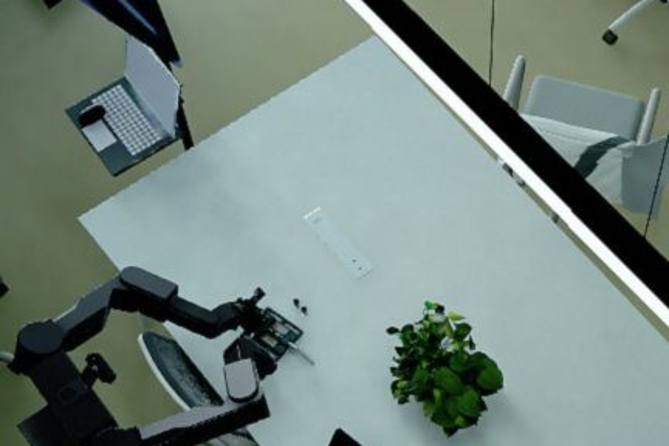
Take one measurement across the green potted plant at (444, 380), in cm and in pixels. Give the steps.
Actual size: about 36.3 cm
Edge pixels: (407, 325), (474, 424)
Size in pixels = sqrt((474 - 407)^2 + (424 - 325)^2) = 120 px
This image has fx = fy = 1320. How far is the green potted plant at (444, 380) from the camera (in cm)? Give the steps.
Depth = focal length * actual size / size in pixels = 1320 * 36.3 / 120 = 399.3 cm
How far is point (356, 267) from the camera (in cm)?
422.9
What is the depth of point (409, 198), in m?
4.361
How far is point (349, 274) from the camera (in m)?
4.218
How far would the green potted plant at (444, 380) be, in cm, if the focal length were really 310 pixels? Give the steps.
Depth = focal length * actual size / size in pixels = 310 * 36.3 / 120 = 93.8 cm
